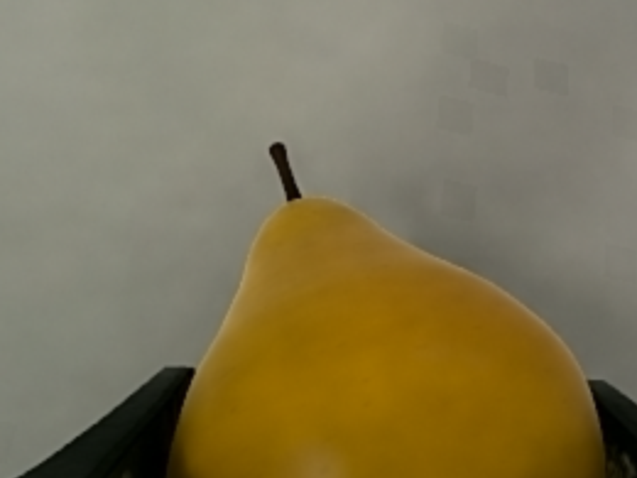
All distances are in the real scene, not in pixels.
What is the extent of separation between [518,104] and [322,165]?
0.275ft

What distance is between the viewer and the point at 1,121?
0.194 meters

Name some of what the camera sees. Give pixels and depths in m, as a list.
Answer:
- yellow fruit (376, 381): 0.080 m

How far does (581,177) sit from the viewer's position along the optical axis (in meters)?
0.232

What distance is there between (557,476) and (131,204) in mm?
153

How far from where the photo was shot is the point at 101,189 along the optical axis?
196 mm

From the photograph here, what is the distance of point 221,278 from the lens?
0.650 ft

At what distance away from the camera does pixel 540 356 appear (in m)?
0.089

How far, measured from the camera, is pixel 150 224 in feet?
0.646

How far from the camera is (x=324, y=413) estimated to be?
80 mm

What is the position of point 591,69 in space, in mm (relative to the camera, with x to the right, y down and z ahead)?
(112, -70, 244)

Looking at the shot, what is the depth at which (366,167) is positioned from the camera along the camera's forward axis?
21.6 centimetres

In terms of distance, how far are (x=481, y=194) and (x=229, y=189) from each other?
0.301ft

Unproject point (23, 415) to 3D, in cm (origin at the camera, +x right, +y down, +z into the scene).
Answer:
(-8.4, 5.0, 18.0)
